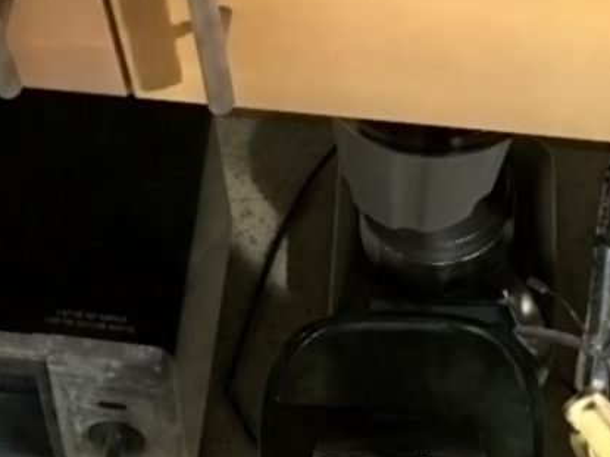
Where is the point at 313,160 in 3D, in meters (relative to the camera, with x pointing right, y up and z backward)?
(0.006, 0.051, -1.598)

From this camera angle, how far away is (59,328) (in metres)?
1.317

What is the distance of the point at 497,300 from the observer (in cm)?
144.4

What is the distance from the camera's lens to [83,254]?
1.338 meters

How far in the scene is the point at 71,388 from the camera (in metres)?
1.325

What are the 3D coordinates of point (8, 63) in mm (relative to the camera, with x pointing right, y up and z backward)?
(-126, 70, -888)

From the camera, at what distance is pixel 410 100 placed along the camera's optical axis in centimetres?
92.8

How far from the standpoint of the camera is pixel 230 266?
1564mm

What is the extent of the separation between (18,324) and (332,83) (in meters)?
0.458

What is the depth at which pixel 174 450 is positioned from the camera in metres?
1.370

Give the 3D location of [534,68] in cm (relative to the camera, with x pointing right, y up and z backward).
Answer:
(9.5, 6.7, -88.8)

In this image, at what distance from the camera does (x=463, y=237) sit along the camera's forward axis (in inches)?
54.69

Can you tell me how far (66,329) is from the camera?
131.6cm
